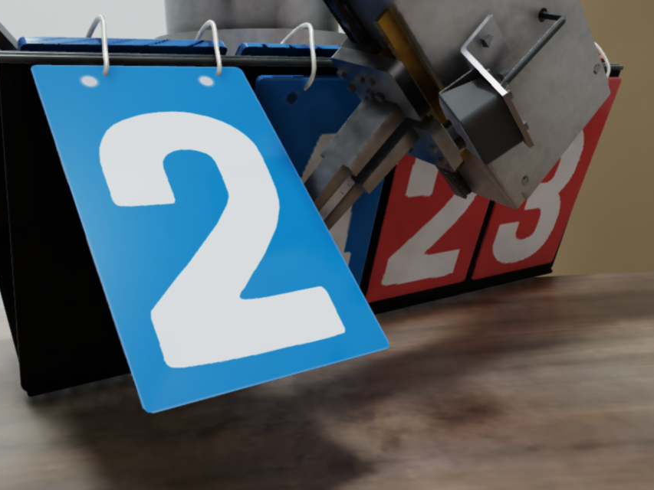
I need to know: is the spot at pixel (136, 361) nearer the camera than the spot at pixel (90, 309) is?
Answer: Yes
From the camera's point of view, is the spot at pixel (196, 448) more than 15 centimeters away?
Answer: Yes
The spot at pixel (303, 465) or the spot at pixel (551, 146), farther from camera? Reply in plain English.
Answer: The spot at pixel (551, 146), it's more distant.
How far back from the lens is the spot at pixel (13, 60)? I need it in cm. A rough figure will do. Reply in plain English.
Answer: That's 24 centimeters.
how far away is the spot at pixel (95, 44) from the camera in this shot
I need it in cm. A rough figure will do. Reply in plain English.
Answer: Somewhere near 26 centimeters.
